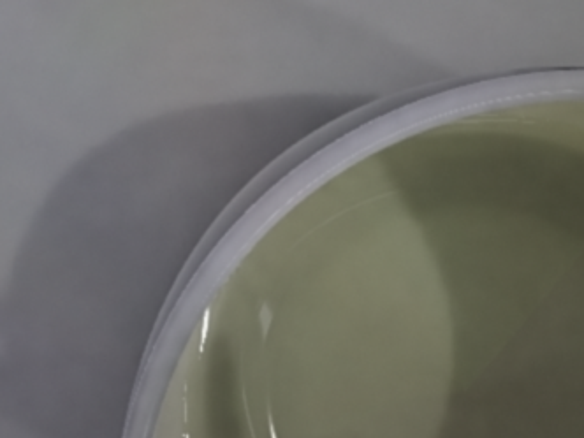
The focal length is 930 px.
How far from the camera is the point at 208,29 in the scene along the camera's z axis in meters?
0.165

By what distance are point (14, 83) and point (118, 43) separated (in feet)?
0.068

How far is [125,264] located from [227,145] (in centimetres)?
2.8

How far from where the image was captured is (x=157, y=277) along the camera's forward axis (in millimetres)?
165

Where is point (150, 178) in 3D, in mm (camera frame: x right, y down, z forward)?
(-25, -7, 165)

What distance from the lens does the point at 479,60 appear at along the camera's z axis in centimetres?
16.1

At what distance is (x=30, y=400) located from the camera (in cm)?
16.7

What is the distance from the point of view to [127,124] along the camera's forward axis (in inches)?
6.52

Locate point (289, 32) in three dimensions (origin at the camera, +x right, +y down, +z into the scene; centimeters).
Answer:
(-0.1, -3.3, 16.4)

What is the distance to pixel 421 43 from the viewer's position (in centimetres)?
16.2

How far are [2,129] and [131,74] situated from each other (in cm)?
2.6

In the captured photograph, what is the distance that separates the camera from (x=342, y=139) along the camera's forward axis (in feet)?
0.250

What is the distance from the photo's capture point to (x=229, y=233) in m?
0.077

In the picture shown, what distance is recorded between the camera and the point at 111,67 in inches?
6.53

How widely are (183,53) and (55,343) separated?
57 mm

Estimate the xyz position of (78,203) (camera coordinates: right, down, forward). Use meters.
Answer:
(-0.039, -0.003, 0.166)
